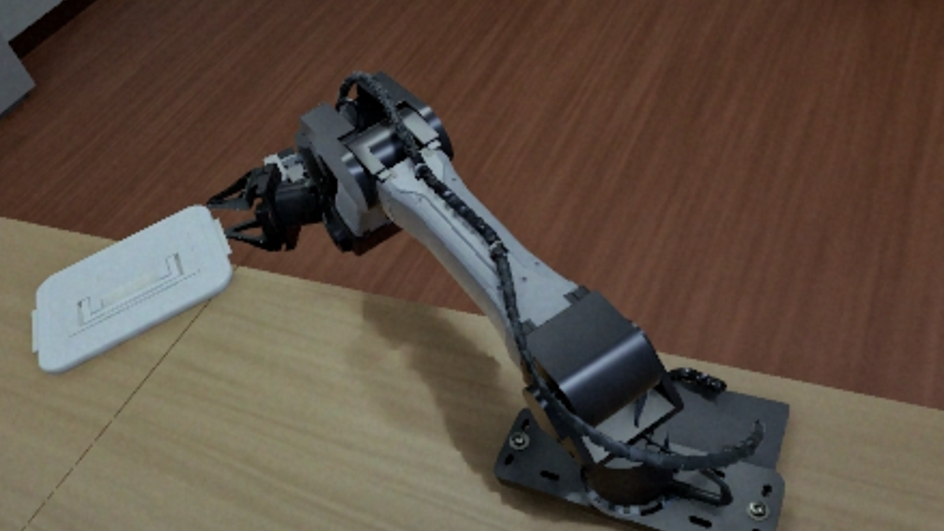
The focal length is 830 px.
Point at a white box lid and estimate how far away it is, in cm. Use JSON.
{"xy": [119, 304], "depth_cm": 99.7}
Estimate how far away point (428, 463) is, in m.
0.70
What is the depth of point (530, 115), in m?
2.26
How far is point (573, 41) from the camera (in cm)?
246.5
